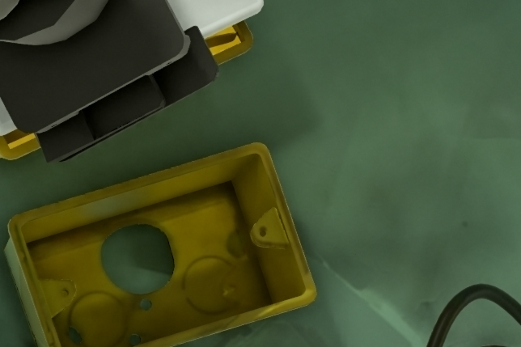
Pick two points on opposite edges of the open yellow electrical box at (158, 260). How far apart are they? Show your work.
True size ≈ 10.9 cm
Endpoints: (21, 302), (292, 220)
Size in the image = √((292 - 21)² + (302 - 220)²) = 283 px
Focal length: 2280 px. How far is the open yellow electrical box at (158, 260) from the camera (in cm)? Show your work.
Distance = focal length × true size / size in the image = 2280 × 10.9 / 283 = 87.8 cm
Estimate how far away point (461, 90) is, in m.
0.967
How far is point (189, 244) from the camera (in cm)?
91.8
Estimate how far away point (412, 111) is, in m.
0.959
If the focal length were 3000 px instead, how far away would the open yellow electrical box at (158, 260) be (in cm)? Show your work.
Distance = focal length × true size / size in the image = 3000 × 10.9 / 283 = 115.5 cm
